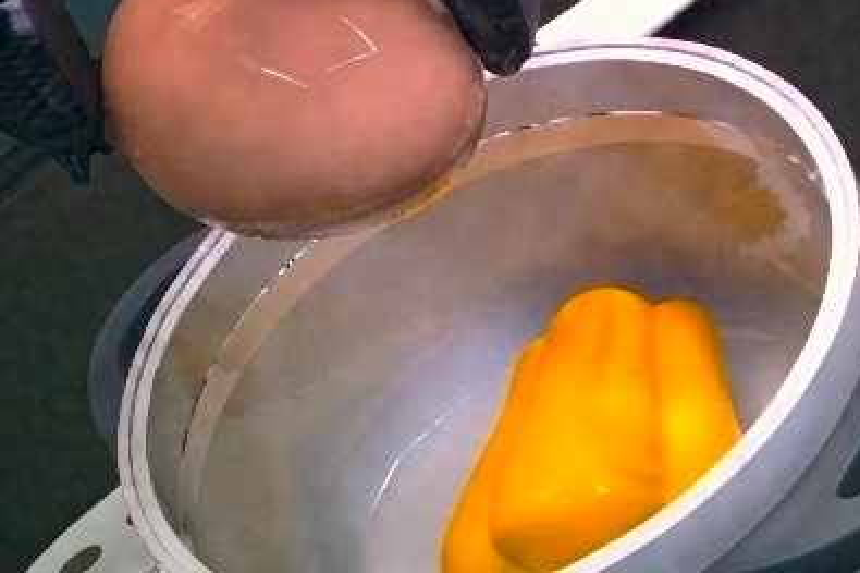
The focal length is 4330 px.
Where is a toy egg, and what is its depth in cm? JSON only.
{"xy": [312, 114], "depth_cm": 55.6}
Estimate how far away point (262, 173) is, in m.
0.561
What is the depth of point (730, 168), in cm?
66.5
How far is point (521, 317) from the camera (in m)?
0.696
